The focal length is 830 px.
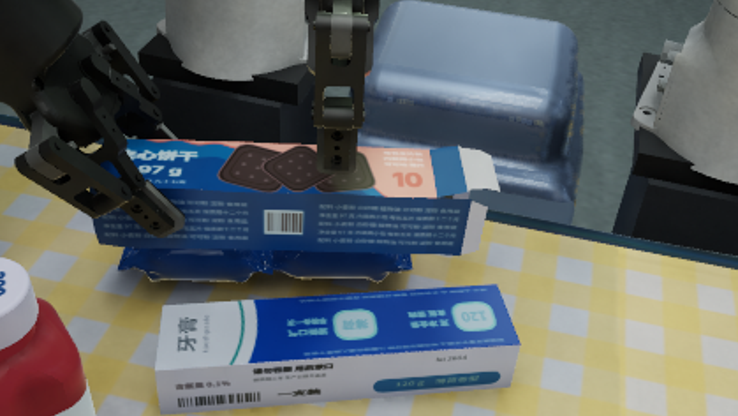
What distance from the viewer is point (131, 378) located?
55.9 cm

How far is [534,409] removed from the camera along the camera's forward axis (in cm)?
55.5

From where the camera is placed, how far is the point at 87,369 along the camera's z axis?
563 mm

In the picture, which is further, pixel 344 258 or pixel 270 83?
pixel 270 83

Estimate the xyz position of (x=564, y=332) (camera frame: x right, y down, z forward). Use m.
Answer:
(0.144, 0.091, 0.610)

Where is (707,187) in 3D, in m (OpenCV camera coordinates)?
(0.311, -0.019, 0.757)

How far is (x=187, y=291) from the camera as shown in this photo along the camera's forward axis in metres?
0.62

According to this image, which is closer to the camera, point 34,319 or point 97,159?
point 34,319

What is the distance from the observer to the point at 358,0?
410mm

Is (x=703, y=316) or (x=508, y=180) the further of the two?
(x=508, y=180)

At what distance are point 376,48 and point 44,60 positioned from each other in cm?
47.9

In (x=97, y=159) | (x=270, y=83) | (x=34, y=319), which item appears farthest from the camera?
(x=270, y=83)

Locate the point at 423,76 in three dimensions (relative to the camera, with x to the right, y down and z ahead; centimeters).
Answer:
(5.5, -13.1, 82.9)

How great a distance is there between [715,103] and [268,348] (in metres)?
0.45

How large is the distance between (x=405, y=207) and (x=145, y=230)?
0.533 ft

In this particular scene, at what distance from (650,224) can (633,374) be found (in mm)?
243

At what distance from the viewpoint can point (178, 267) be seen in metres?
0.61

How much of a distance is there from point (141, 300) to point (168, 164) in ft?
0.46

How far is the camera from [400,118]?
0.84 metres

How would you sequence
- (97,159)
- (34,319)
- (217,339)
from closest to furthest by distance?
(34,319) → (97,159) → (217,339)

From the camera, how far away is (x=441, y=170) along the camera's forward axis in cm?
53.4

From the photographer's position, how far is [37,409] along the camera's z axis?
374mm

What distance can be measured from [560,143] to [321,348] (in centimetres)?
40.8
